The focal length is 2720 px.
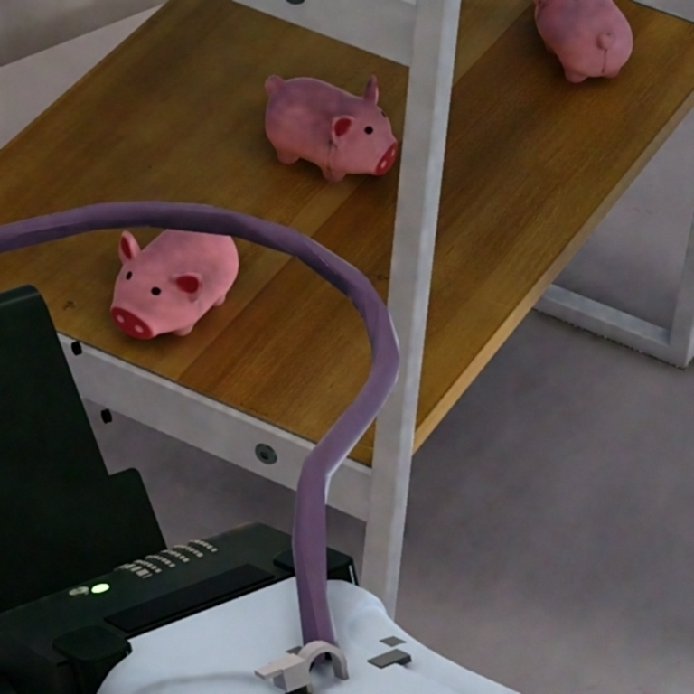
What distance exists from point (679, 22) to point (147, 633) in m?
0.573

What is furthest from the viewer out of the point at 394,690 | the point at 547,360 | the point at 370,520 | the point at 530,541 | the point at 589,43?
the point at 547,360

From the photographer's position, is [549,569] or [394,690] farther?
[549,569]

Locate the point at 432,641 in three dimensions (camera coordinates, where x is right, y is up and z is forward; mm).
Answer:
(32, -112, 1034)

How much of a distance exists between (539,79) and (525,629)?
210 mm

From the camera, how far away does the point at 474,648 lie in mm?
1032

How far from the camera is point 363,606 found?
1.768ft

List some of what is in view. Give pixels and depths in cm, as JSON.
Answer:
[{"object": "pink plastic toy", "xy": [158, 302], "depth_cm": 88.4}]

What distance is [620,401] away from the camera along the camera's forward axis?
3.746ft

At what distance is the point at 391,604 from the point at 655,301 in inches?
13.14

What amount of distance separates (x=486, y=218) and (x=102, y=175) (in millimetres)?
137

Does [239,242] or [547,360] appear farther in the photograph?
[547,360]

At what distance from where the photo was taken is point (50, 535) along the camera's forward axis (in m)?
0.619

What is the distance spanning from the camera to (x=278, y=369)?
2.934 feet

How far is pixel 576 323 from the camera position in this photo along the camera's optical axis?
117.4 cm

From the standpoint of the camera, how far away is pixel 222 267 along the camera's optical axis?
898mm

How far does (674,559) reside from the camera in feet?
3.524

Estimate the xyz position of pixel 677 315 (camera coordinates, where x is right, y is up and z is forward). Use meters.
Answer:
(0.139, 0.013, 1.143)
